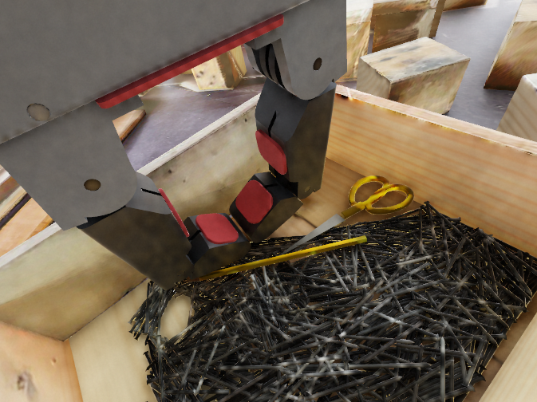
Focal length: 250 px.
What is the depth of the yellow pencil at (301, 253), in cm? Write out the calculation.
Actual span ≈ 16.3 cm
Edges: (183, 281), (366, 238)
Apparent span = √((366 − 183)² + (281 − 238)²) = 188 px
Depth = focal length × actual span / apparent span = 250 × 16.3 / 188 = 21.7 cm
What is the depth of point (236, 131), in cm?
21.7
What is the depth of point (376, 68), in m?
0.32
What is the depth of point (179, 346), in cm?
19.4
